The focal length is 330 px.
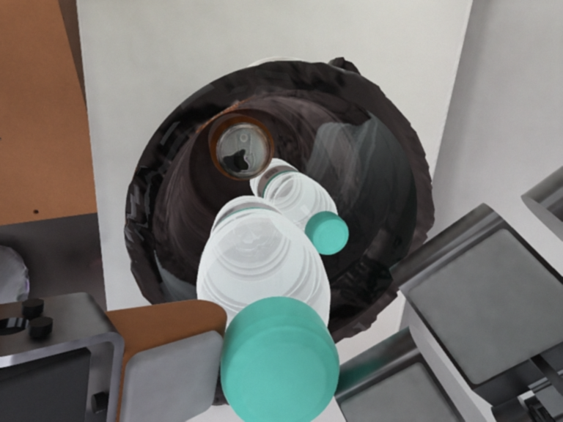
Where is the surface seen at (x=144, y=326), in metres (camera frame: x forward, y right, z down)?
(0.079, -0.033, 0.028)

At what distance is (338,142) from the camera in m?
0.300

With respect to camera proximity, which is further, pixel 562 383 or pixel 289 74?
pixel 289 74

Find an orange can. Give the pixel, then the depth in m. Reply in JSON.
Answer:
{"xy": [229, 144], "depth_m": 0.318}

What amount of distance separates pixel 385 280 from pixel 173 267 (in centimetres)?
15.5

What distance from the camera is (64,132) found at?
737 millimetres

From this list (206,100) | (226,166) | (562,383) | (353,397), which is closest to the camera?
(562,383)

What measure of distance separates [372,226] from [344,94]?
5.02 inches

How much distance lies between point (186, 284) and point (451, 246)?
194 millimetres

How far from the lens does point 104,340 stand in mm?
65

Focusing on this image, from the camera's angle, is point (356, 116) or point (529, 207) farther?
point (356, 116)

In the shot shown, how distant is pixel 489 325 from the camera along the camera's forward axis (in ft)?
0.226

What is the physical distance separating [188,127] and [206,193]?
0.859ft

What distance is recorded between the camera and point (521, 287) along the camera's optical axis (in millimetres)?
67

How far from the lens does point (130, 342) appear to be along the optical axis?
2.85 inches

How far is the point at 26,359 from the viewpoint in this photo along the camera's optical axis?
0.056m

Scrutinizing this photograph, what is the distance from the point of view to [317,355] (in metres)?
0.084

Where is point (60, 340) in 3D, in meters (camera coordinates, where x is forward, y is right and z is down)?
(0.060, -0.041, 0.024)
